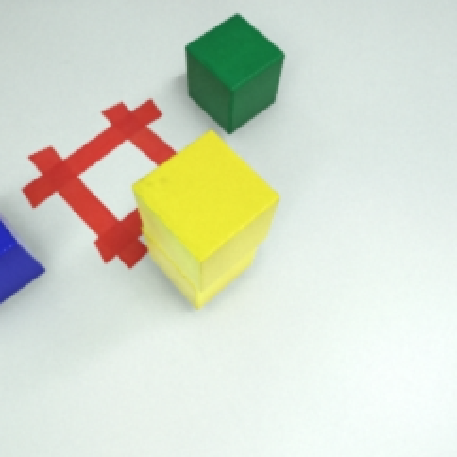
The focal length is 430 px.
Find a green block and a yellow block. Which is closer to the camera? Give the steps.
Green block: at (227, 76), depth: about 28.5 cm
Yellow block: at (191, 195), depth: about 19.6 cm
Depths: 19.6 < 28.5
Closer: yellow block
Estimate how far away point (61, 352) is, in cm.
26.6
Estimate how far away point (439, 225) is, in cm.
30.8
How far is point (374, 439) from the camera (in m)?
0.255
